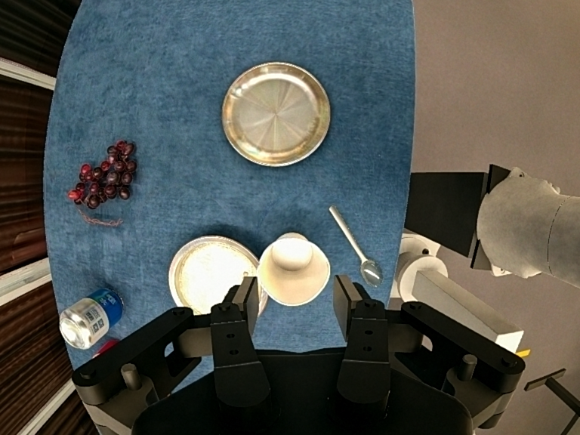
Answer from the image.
- Estimate depth: the metal bowl at <178, 297>.
- about 34.3 cm
- The silver metal plate at <285, 118> — depth?
- about 34.6 cm
- Find the depth of the white cup at <294, 260>.
- about 36.8 cm
- How far away does the point at <147, 352> sit from the point where this was shot?
- about 7.4 cm
- What's the straight distance from the dark red grapes at <115, 179> over to the metal bowl at <178, 297>?
- about 18.5 cm
